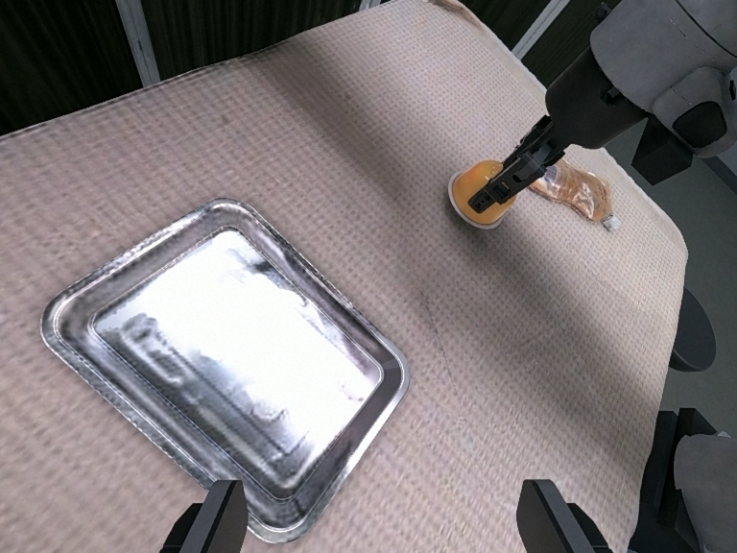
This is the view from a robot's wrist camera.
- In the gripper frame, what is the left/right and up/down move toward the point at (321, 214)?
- 5.5 centimeters left, then 4.6 centimeters up
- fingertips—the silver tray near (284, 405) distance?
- 18.6 centimeters
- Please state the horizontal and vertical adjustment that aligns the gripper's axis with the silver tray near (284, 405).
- 7.6 centimeters left, then 9.6 centimeters down
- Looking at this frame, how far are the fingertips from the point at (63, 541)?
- 24.1 centimeters
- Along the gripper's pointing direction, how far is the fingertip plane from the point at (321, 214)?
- 27.2 centimeters
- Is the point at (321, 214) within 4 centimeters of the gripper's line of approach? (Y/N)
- N
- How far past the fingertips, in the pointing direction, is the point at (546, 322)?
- 29.1 centimeters
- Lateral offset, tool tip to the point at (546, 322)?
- 22.8 centimeters right
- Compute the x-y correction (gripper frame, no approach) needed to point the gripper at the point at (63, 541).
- 19.7 centimeters left, then 12.7 centimeters down
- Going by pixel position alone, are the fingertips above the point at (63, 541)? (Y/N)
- Y
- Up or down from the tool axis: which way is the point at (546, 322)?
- down
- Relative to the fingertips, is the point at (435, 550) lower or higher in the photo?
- lower
